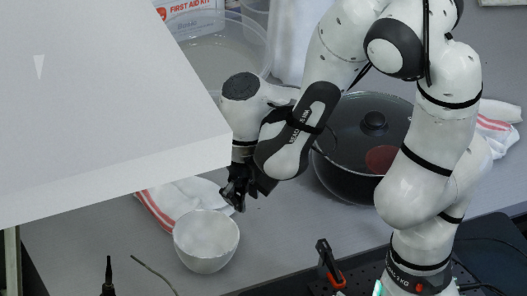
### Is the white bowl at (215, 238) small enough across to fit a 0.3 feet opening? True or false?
false

